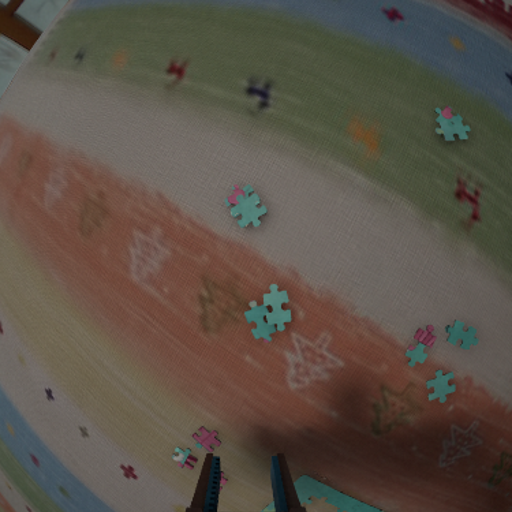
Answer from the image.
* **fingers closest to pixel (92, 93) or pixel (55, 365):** pixel (55, 365)
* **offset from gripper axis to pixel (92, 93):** 0.156 m left, 0.290 m up
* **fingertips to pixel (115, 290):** 0.161 m
